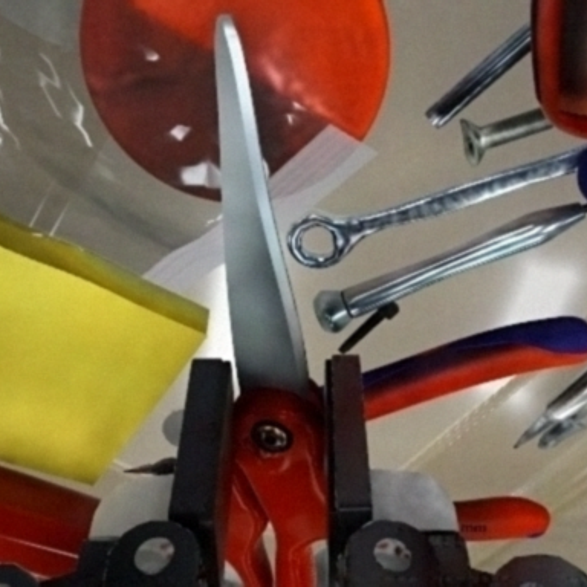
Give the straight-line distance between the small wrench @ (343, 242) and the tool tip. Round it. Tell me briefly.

roughly 4 cm

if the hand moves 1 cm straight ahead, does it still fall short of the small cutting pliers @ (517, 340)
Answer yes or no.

Yes

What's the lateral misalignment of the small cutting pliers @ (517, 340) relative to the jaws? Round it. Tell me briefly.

Looks like 6 cm to the right.

